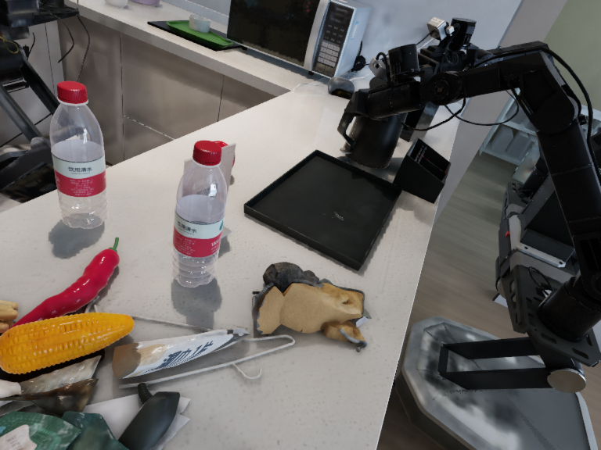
What's the real length of the wrapped wet wipe at (183, 346), longest dimension?
A) 94 mm
B) 147 mm
C) 229 mm
Answer:
B
From the camera, how far is the yellow toy corn cob at (104, 331)?
A) 196 mm
B) 393 mm
Answer:
B
I need the width of the wrapped wet wipe at (183, 346).
A) 17 mm
B) 51 mm
C) 10 mm
D) 29 mm
Answer:
D
